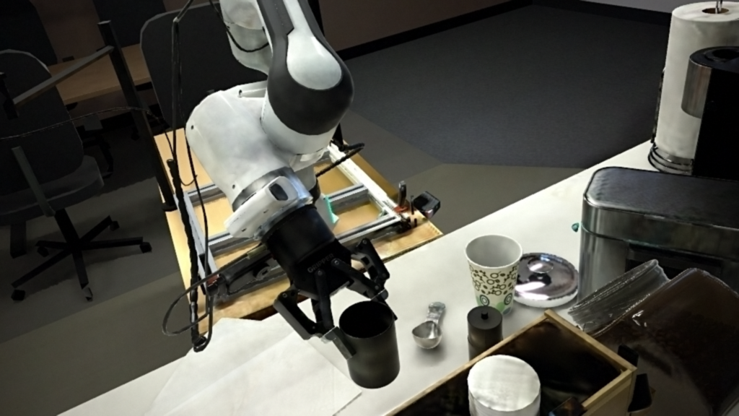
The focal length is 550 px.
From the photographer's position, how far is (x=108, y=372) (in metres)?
2.126

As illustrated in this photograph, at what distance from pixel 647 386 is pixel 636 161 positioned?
2.652 feet

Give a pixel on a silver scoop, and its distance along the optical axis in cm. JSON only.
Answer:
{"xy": [429, 329], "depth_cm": 88.1}

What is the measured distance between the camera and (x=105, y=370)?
2.138 m

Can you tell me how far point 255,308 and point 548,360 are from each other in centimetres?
78.4

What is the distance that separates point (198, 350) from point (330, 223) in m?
0.646

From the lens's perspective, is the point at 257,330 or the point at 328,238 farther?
the point at 257,330

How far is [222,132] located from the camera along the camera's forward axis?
2.120ft

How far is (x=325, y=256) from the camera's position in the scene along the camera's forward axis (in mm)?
657

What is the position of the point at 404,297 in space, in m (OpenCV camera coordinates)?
(0.061, 0.156, 0.963)

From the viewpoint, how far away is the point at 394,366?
0.650 meters

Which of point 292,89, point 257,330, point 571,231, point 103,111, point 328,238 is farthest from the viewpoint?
point 103,111

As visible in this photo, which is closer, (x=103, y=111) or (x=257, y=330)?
(x=257, y=330)

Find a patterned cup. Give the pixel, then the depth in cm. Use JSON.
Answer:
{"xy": [496, 280], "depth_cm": 84.0}

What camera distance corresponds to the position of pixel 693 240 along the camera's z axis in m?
0.704

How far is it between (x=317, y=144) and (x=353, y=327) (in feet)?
0.749

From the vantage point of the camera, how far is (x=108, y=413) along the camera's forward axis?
83.2cm

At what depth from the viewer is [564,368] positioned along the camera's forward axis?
1.804ft

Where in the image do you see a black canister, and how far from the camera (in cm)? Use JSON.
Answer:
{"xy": [360, 328], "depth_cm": 68.0}

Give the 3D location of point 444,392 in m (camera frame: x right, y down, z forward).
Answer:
(0.074, 0.182, 0.545)
